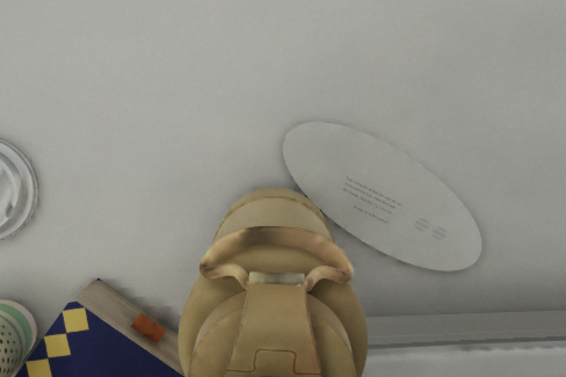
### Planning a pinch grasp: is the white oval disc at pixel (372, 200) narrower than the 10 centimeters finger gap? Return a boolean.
True

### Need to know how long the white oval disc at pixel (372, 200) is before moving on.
Approximately 19.2 centimeters

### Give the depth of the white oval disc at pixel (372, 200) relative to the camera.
Approximately 43.0 centimeters

